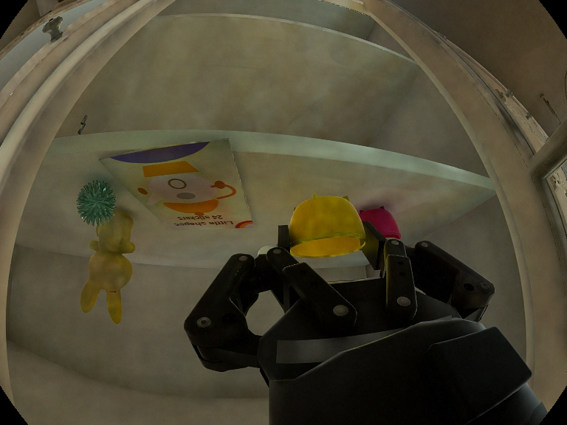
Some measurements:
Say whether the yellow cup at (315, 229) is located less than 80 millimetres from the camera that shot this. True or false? False
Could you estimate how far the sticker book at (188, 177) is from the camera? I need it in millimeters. 163 millimetres
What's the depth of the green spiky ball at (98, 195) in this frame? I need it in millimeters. 144 millimetres
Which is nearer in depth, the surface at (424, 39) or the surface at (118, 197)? The surface at (118, 197)
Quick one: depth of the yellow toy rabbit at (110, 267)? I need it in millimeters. 177 millimetres
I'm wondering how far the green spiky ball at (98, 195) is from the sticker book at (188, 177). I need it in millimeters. 82 millimetres
